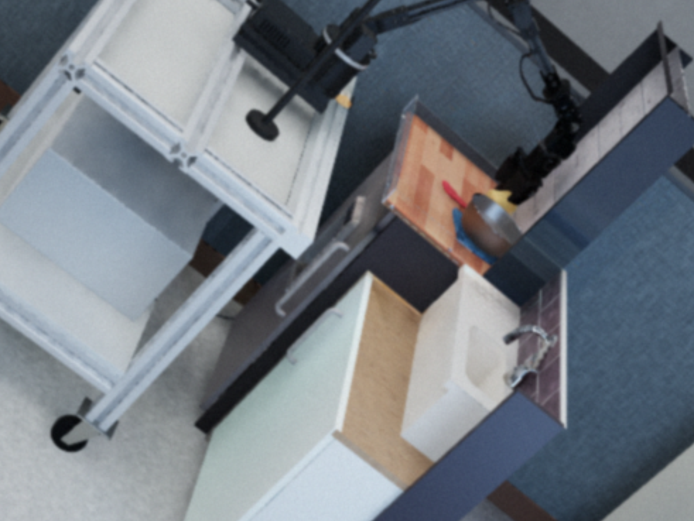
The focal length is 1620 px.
The silver metal bowl seen at [493, 240] lies at roughly 2.67 m from the camera.
Measured from the camera, the farther of the cupboard door seen at [250, 432] and the point at [457, 99] is the point at [457, 99].
The nearer to the camera, of the dark grey door seen at [276, 314] and the point at [221, 182], is the point at [221, 182].
A straight line from the dark grey door seen at [276, 314] to the point at [457, 99] would be 0.54 m long.
The distance from the camera to the point at [236, 195] is 2.31 m.
